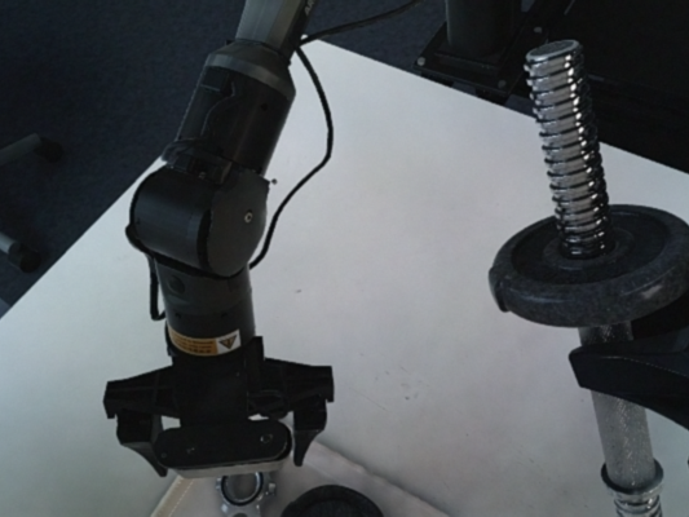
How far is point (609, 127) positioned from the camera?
1.029m

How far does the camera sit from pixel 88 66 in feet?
7.073

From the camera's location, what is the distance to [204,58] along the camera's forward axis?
207.0cm

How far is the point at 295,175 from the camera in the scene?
786mm

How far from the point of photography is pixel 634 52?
0.811m

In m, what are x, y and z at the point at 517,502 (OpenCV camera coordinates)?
(0.139, 0.196, 0.556)

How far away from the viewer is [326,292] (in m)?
0.695

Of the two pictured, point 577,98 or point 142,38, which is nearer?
point 577,98

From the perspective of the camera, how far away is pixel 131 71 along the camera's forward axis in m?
2.103

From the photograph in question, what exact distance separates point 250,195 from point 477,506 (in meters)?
0.327

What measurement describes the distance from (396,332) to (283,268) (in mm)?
143

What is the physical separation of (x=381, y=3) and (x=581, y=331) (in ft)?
6.188

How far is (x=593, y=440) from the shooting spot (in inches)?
22.43

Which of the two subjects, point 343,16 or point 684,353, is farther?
point 343,16

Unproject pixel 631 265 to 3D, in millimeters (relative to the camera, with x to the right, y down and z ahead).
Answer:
(126, 3, 303)

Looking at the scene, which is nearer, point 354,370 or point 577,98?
point 577,98

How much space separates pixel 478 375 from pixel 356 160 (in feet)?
0.950
